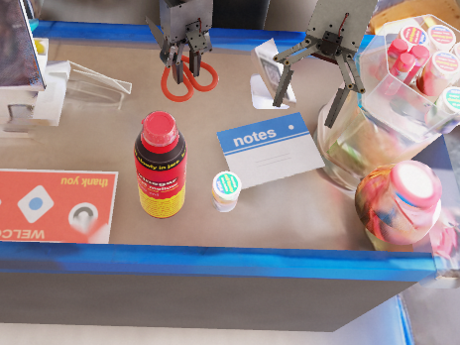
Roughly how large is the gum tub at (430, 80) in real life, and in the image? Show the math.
Actual size ~ 8.3 cm
Opposite edges: (423, 93), (452, 53)
Size in pixels = sqrt((452 - 423)**2 + (93 - 53)**2) = 49 px
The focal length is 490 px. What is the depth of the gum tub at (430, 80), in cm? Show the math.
Distance from the camera = focal length * actual size / size in pixels = 490 * 8.3 / 49 = 83.0 cm
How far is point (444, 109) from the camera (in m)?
0.797
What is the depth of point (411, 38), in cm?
85.7
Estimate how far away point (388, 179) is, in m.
0.875
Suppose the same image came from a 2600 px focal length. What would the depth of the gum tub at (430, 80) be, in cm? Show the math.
Distance from the camera = focal length * actual size / size in pixels = 2600 * 8.3 / 49 = 440.4 cm
